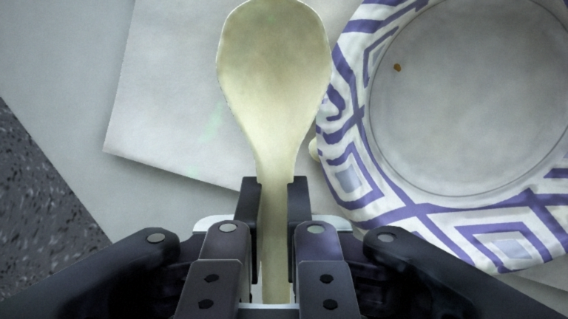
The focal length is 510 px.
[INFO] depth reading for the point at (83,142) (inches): 9.9
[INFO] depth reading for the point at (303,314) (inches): 3.9
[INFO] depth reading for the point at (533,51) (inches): 9.3
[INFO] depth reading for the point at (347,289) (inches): 4.2
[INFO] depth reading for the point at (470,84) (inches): 9.5
